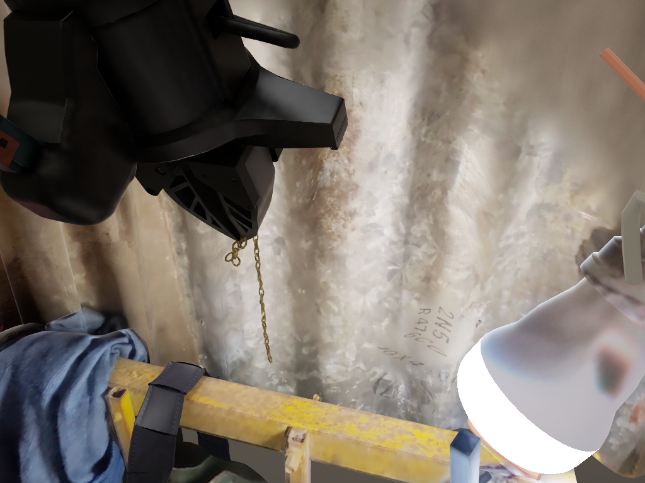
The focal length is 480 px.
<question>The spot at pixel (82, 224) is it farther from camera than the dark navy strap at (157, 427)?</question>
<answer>no</answer>
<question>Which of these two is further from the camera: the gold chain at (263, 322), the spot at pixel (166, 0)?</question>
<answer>the gold chain at (263, 322)</answer>
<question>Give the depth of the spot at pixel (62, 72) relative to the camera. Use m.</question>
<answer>0.143 m</answer>
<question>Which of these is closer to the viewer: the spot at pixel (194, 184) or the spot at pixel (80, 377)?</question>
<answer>the spot at pixel (194, 184)</answer>
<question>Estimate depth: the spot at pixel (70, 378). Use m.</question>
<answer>0.367 m</answer>
